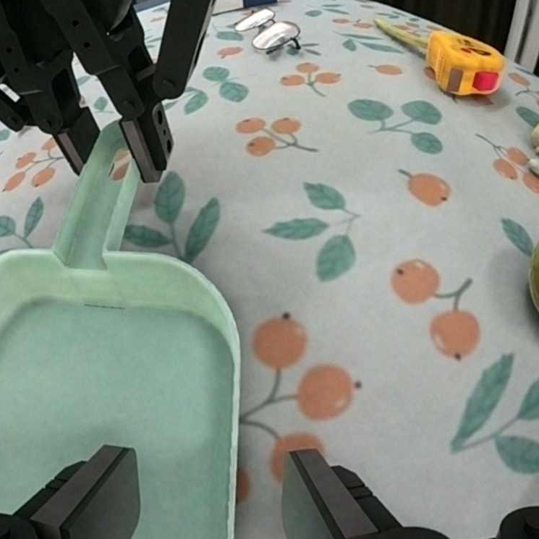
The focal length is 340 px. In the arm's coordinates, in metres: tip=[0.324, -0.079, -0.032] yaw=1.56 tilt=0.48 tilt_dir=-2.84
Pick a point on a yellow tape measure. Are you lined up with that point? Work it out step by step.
Yellow tape measure: at (472, 64)
Where the gripper would land: (229, 488)
Gap right in the picture ≈ 0.190 m
Gap up in the picture ≈ 0.228 m
Picture right, in the arm's axes = (cos(yaw), sin(yaw)) = (cos(1.56), sin(1.56)) = (0.011, 1.000)
Picture up, in the arm's axes = (-sin(yaw), cos(yaw)) = (-1.000, 0.011)
Move = gap right · picture right + gap up · picture up = 0.190 · (0.011, 1.000) + 0.228 · (-1.000, 0.011) = (-0.226, 0.193) m
Target = tip + move = (0.324, -0.079) + (-0.226, 0.193) = (0.098, 0.114) m
Distance to move = √((-0.226)² + 0.193²) = 0.297 m
Lined up (within 0.02 m)? 0.297 ≥ 0.02, so no
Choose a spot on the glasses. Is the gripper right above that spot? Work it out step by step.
Glasses: at (273, 32)
Where the gripper would land: (229, 488)
Gap right in the picture ≈ 0.047 m
Gap up in the picture ≈ 0.344 m
Picture right, in the arm's axes = (cos(yaw), sin(yaw)) = (cos(1.56), sin(1.56)) = (0.011, 1.000)
Picture up, in the arm's axes = (-sin(yaw), cos(yaw)) = (-1.000, 0.011)
Move = gap right · picture right + gap up · picture up = 0.047 · (0.011, 1.000) + 0.344 · (-1.000, 0.011) = (-0.343, 0.051) m
Target = tip + move = (0.324, -0.079) + (-0.343, 0.051) = (-0.019, -0.028) m
Distance to move = √((-0.343)² + 0.051²) = 0.347 m
Lined up (within 0.02 m)? 0.347 ≥ 0.02, so no
